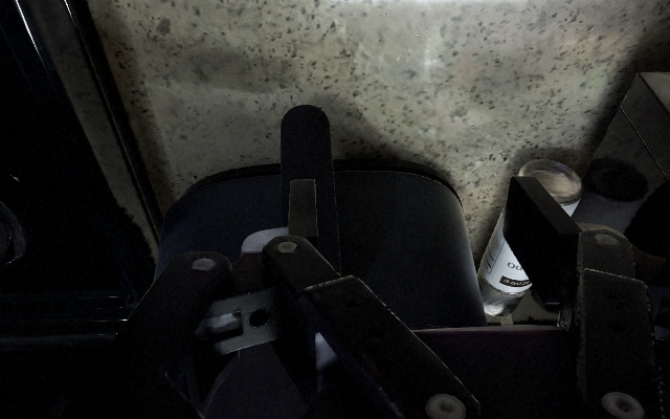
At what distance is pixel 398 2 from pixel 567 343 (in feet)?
0.940

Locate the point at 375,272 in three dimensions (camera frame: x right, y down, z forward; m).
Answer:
(0.027, 0.042, 0.356)

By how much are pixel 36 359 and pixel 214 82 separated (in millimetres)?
313

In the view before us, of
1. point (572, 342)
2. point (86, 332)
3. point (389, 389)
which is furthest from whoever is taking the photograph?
point (86, 332)

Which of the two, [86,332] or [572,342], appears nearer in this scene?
[572,342]

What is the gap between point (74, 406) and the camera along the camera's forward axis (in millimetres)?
81

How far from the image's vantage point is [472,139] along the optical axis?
429 millimetres

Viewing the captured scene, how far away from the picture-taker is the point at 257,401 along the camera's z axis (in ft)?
0.989

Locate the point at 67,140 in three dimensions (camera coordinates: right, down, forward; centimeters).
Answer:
(-16.4, -4.2, 33.0)

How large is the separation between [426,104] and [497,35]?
6.9 cm

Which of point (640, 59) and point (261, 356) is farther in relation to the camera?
point (640, 59)

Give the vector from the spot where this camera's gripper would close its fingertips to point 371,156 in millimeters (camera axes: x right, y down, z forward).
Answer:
(6, -40, 263)

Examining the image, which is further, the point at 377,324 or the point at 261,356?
the point at 261,356

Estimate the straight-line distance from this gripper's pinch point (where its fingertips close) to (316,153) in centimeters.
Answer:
17.0

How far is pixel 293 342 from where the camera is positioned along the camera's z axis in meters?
0.126

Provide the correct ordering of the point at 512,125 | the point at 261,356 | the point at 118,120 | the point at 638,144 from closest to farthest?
the point at 261,356, the point at 638,144, the point at 118,120, the point at 512,125

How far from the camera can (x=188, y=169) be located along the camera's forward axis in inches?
17.17

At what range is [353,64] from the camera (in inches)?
14.61

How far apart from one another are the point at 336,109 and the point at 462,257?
0.470 ft

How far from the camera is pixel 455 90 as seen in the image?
39.2 cm

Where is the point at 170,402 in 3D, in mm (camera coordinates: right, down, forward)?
(-25, 29, 82)

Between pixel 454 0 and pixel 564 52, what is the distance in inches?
3.67

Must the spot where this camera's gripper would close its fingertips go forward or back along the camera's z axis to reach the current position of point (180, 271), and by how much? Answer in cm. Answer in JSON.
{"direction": "back", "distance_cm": 6.0}

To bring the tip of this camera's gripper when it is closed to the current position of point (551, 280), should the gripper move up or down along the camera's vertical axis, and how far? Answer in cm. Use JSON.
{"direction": "down", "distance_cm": 2.1}

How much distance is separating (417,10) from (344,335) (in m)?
0.300

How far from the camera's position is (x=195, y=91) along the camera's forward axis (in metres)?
0.381

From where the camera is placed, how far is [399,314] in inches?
13.29
